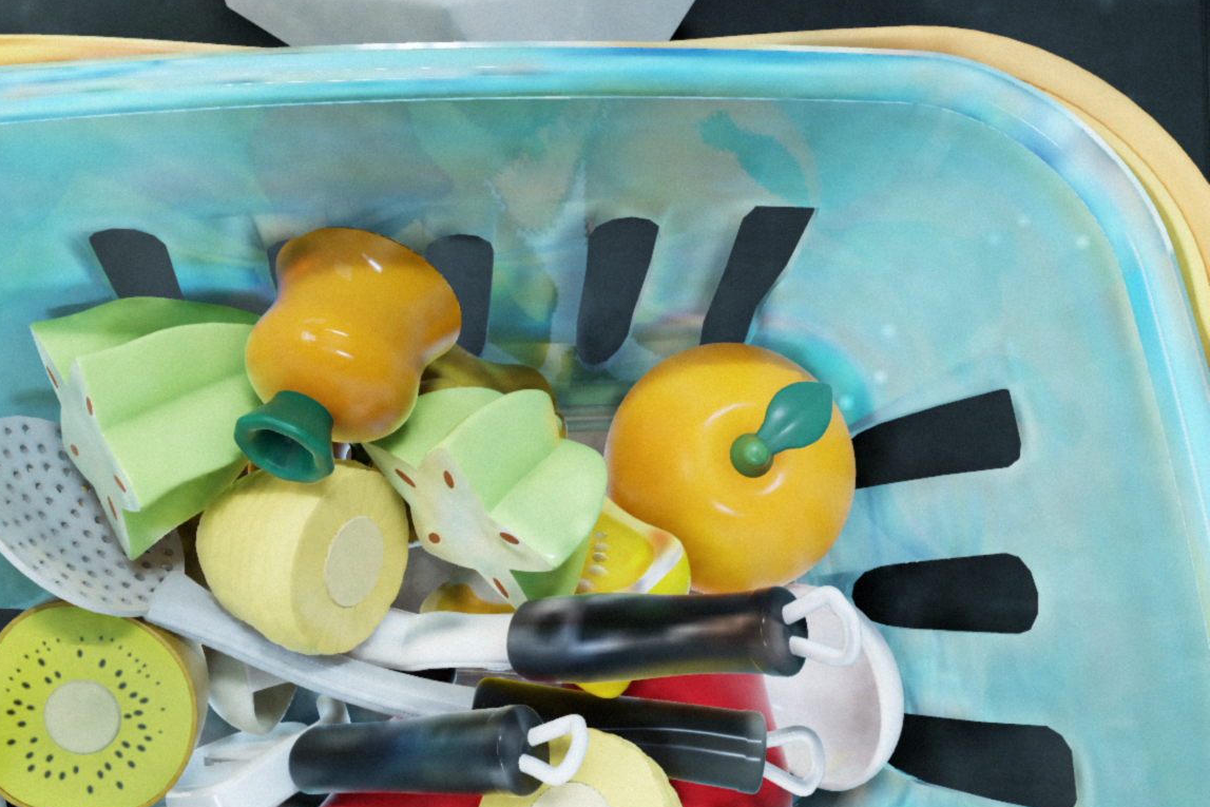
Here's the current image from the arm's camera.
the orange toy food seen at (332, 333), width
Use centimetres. approx. 3.3 cm
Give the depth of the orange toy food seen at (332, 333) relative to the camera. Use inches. approx. 9.1 in
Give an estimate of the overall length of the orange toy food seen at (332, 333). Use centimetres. approx. 4.9 cm
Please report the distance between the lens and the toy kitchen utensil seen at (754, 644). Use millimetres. approx. 208 mm
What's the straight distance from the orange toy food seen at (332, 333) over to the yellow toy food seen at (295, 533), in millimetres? approx. 39 mm
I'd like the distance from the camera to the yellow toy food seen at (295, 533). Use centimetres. approx. 23.9 cm
